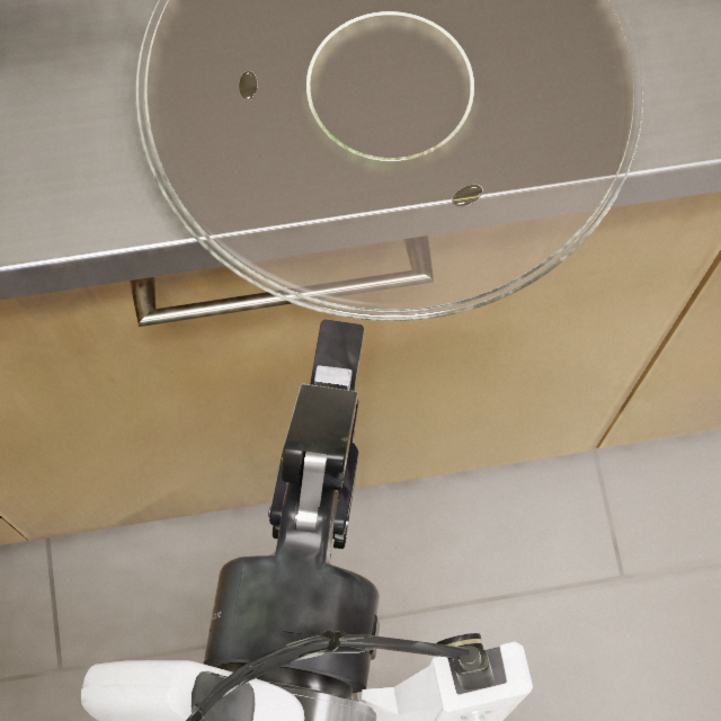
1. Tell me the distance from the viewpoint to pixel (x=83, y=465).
Looks like 120cm.
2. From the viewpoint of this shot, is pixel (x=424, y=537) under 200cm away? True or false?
True.
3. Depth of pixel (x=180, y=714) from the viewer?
The depth is 56cm.
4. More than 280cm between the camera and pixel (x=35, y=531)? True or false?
False.
